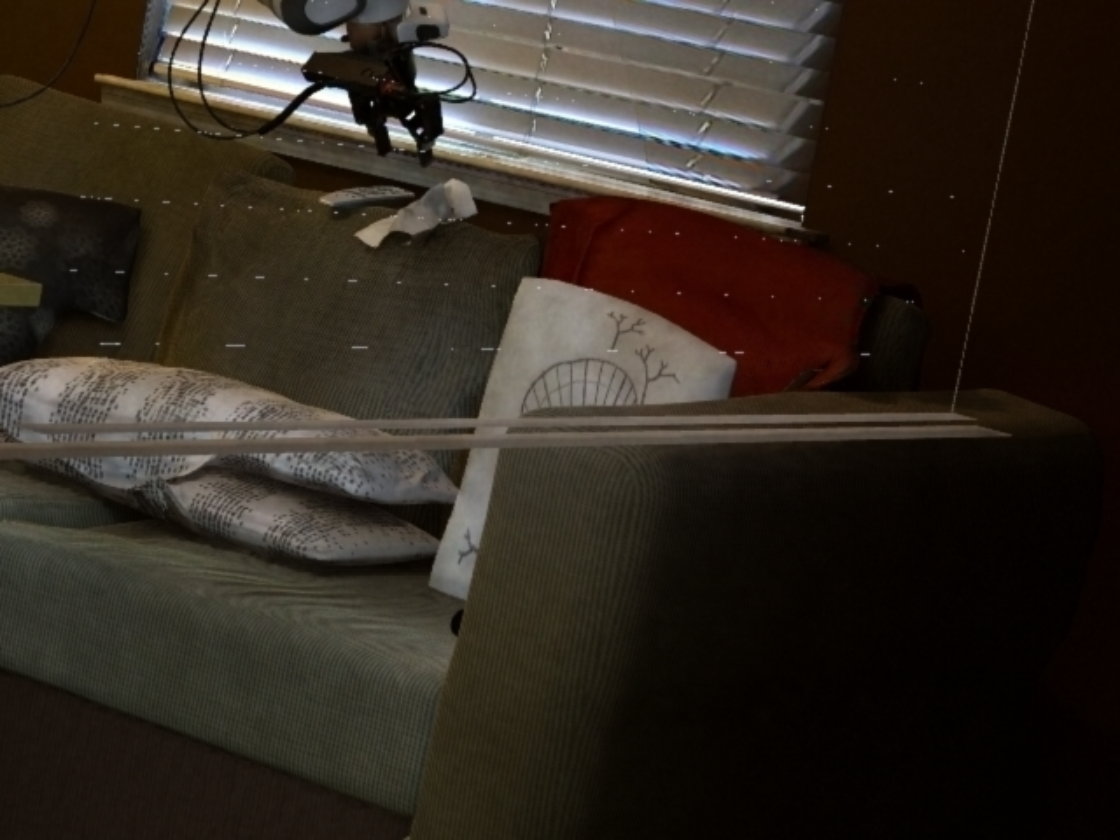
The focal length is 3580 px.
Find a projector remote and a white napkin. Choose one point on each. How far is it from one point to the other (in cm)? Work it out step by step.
Projector remote: at (380, 193), depth ≈ 482.1 cm
White napkin: at (441, 200), depth ≈ 471.0 cm
Offset across the image ≈ 8.8 cm
Depth offset = 482.1 - 471.0 = 11.1 cm
Straight-line distance = √(offset across the image² + depth offset²) = √(8.8² + 11.1²) = 14.2 cm
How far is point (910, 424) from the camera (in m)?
4.05
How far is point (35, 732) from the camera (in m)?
4.12
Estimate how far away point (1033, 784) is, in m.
4.61
